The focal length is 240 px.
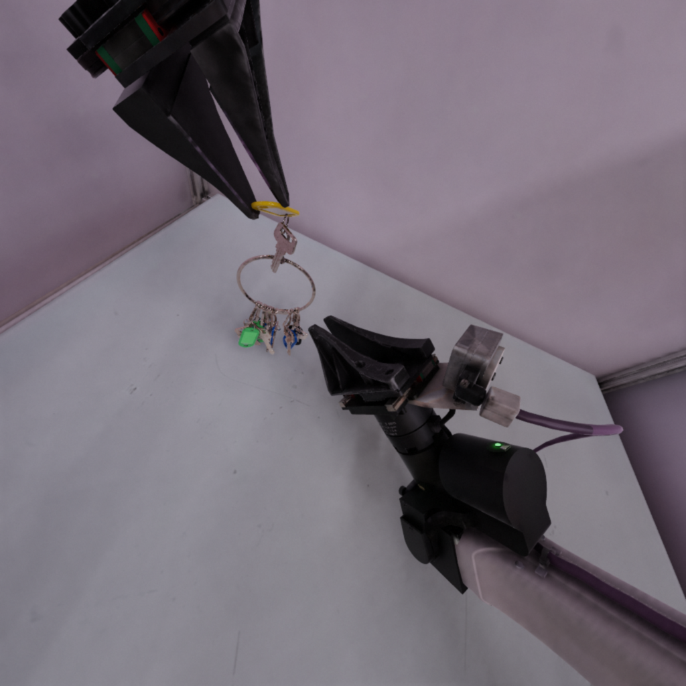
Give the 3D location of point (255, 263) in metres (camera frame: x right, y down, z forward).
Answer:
(-0.180, -0.163, 0.491)

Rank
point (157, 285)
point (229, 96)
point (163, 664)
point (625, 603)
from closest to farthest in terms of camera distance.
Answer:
point (229, 96), point (625, 603), point (163, 664), point (157, 285)

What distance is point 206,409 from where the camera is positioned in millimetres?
327

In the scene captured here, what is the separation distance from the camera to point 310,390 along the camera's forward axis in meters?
0.39

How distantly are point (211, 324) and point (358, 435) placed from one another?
29.8 cm

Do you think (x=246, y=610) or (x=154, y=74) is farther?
(x=246, y=610)

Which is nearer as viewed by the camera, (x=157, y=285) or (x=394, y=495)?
(x=394, y=495)

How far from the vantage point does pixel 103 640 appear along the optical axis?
21.0 cm

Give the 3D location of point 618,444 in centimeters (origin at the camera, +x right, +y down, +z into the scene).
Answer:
(62.6, 23.1, 54.4)

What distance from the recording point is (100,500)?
25.3 cm

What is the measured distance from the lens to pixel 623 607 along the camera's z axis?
14.0 cm

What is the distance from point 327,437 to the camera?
1.169ft

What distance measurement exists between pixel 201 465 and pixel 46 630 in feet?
0.50

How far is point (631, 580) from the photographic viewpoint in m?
0.39

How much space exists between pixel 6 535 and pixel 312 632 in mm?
309

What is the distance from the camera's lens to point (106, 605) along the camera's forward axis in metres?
0.22

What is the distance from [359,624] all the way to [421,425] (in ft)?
0.80
